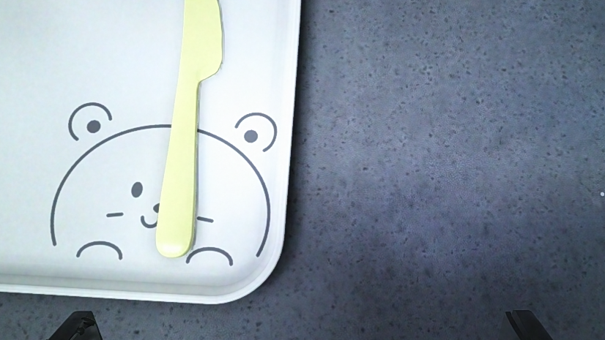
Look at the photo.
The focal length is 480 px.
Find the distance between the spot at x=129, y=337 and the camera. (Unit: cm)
The spot at x=129, y=337 sits about 24.5 cm away.
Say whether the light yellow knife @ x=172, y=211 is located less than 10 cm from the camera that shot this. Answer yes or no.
no
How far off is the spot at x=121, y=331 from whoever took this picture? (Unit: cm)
Depth: 24.6 cm.
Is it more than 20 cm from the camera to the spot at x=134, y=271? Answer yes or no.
yes
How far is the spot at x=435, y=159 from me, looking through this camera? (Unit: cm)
It's roughly 25.4 cm from the lens.
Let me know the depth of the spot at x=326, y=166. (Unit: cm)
Roughly 25.7 cm from the viewpoint.
